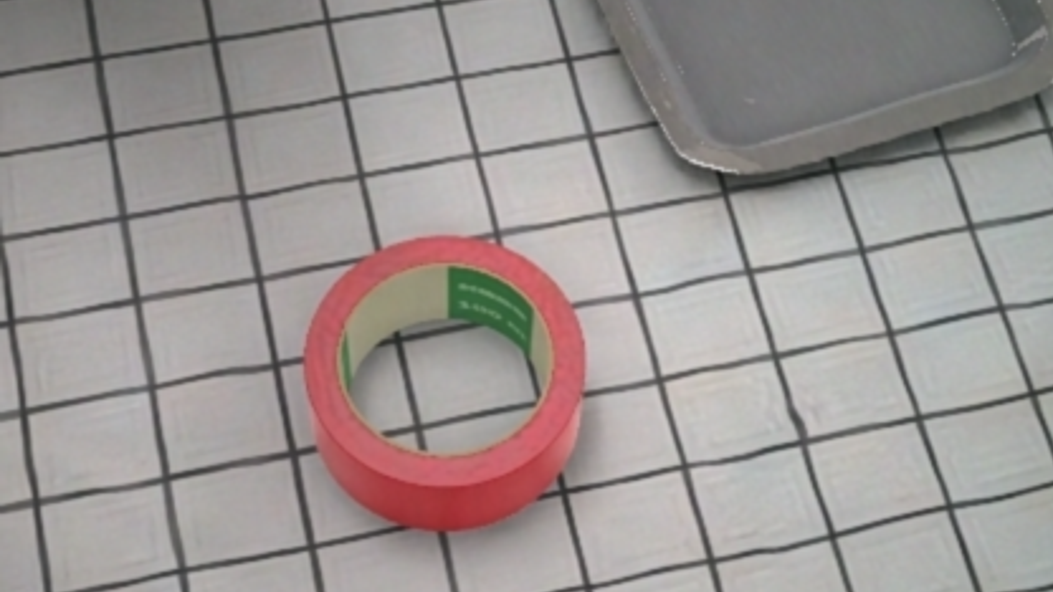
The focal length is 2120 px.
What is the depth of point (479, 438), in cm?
80.5
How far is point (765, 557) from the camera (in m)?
0.792
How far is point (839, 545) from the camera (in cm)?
79.6
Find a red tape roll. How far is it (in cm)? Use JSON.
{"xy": [363, 314], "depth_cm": 78.8}
